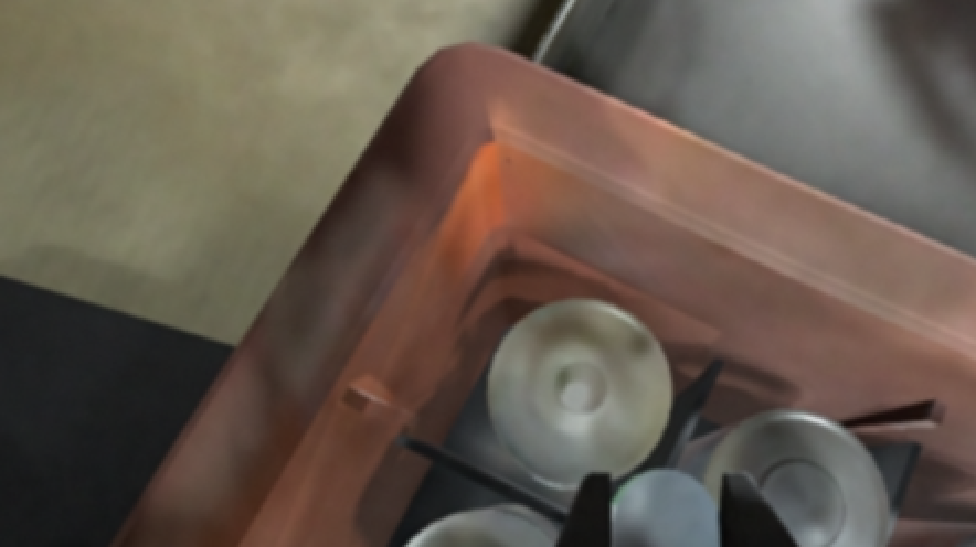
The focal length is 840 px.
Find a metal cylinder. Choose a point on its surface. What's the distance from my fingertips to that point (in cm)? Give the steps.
Where the fingertips would meet: at (665, 505), depth ≈ 10.8 cm
Metal cylinder: at (606, 384), depth ≈ 15.1 cm
Forward = object depth − fingertip depth = 15.1 − 10.8 = 4.3 cm
Right of the fingertips ≈ -0.8 cm
Down from the fingertips ≈ -0.6 cm
Total distance = √(forward² + right² + down²) = √(4.3² + (-0.8)² + (-0.6)²) = 4.4 cm
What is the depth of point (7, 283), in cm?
90.7
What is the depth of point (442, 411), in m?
0.213
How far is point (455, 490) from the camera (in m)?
0.231
